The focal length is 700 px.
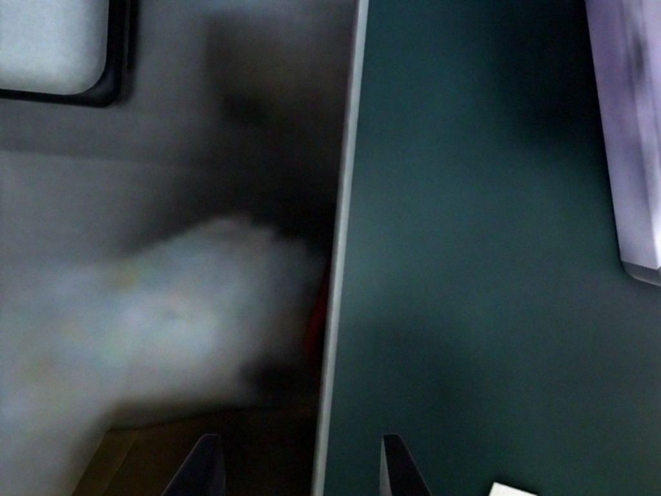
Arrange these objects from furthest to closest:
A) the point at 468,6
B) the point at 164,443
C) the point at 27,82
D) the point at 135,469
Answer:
1. the point at 164,443
2. the point at 135,469
3. the point at 27,82
4. the point at 468,6

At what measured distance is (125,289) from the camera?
88.5cm

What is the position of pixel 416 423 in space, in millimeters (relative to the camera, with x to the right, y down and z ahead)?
(24, 49, 196)

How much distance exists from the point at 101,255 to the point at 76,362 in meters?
0.142

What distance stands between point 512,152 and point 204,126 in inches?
28.48

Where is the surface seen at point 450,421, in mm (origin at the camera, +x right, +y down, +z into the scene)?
(34, 49, 197)

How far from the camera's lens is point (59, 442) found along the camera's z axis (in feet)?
2.950

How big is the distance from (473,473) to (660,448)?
57 millimetres

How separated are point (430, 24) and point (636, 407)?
124 mm

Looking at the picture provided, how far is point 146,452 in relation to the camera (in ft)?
2.675

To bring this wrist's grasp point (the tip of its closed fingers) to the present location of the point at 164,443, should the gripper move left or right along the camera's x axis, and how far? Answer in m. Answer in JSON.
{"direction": "left", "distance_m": 0.193}

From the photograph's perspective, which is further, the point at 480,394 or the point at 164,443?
the point at 164,443

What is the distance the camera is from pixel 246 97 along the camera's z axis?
2.864 ft

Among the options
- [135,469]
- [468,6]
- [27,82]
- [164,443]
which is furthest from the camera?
[164,443]

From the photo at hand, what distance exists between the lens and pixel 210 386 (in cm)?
91.2

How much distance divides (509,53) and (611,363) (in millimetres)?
92

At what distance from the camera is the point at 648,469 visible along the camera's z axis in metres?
0.206

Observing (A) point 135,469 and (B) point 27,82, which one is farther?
(A) point 135,469

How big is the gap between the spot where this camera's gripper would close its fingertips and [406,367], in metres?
0.068

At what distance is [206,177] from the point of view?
0.879m

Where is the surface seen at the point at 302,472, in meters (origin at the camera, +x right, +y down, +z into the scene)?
(-0.029, 0.232, 0.722)

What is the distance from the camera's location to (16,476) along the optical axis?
0.898m

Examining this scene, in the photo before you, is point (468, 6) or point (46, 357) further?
point (46, 357)

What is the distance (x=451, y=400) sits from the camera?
196 millimetres

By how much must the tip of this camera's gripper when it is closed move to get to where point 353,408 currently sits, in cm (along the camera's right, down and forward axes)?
(1.2, 0.6, 6.2)

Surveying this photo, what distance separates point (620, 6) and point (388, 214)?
0.250 ft

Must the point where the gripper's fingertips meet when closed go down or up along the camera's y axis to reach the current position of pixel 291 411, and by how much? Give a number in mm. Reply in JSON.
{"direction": "down", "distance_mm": 173}
